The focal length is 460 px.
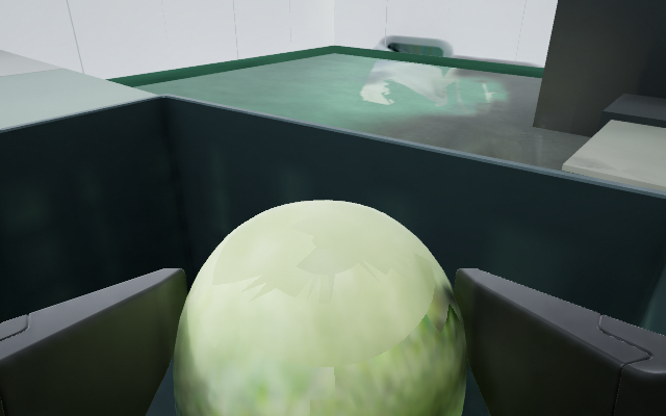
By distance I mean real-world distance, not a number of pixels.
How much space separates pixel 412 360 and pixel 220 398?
0.108ft

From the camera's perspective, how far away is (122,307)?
0.246ft

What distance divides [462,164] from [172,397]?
18.30 inches

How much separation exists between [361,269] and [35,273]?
587 millimetres

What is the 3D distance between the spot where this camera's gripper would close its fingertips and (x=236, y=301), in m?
0.027

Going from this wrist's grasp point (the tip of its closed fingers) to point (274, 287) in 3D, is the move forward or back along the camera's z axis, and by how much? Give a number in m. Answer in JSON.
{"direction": "back", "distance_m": 0.025}

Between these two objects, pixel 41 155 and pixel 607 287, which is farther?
pixel 41 155

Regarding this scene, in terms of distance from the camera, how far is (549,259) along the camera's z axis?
400 mm

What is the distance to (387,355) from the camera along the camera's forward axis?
7.5 cm

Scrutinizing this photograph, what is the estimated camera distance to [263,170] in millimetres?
567

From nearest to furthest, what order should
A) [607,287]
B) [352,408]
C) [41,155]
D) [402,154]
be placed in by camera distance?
[352,408]
[607,287]
[402,154]
[41,155]

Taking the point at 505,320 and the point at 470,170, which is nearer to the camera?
the point at 505,320

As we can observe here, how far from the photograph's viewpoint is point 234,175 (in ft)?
1.976

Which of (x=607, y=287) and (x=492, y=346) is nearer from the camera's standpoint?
(x=492, y=346)

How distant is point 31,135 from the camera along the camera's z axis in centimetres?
50.5

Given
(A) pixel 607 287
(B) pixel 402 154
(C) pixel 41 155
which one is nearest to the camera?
(A) pixel 607 287

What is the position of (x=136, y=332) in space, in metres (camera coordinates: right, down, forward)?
(-0.034, 0.021, 0.079)

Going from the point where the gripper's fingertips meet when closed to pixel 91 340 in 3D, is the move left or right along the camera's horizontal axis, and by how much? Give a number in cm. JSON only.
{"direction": "left", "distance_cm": 3.1}

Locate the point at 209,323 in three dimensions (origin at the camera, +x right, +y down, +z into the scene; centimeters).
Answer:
(-2.2, 2.1, 8.1)

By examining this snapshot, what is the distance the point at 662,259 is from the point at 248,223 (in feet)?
1.209

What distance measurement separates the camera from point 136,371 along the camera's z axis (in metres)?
0.080

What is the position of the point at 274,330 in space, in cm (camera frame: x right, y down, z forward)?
(-1.0, 2.0, 7.5)

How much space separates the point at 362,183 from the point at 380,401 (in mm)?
419

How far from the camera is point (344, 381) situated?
72 mm

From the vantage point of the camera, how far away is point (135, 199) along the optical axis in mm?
629

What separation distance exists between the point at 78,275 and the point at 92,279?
20 mm

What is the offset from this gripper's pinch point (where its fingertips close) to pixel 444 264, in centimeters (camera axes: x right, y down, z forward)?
(11.8, 3.8, 36.0)
